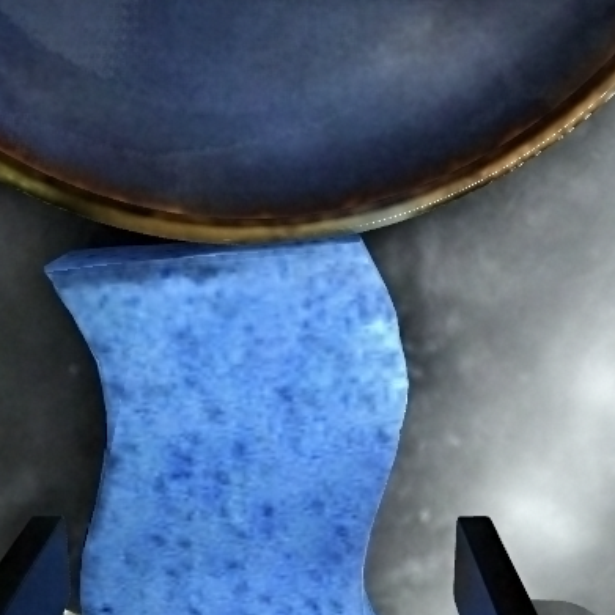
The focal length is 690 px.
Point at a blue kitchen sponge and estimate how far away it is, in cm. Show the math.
Location: (238, 485)
Edges: (102, 465), (396, 451)
Span in the image = sqrt((396 - 102)^2 + (465 - 451)^2) = 294 px
Actual span: about 6.7 cm
Distance from the camera = focal length * actual span / span in the image = 690 * 6.7 / 294 = 15.7 cm
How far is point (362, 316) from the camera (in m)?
0.15
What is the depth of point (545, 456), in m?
0.19
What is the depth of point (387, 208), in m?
0.15
